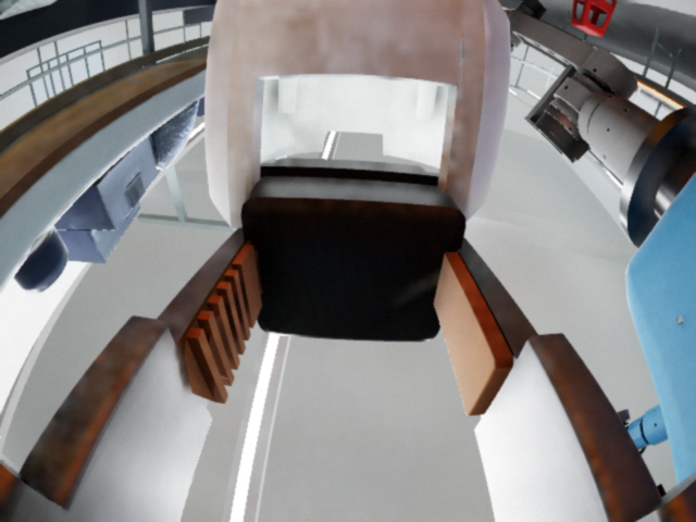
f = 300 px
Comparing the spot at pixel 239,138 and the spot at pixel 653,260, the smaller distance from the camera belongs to the spot at pixel 239,138.
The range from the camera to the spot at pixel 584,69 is 27 centimeters.
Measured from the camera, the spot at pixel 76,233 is 28 centimeters away.
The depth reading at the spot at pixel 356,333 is 8 centimeters.
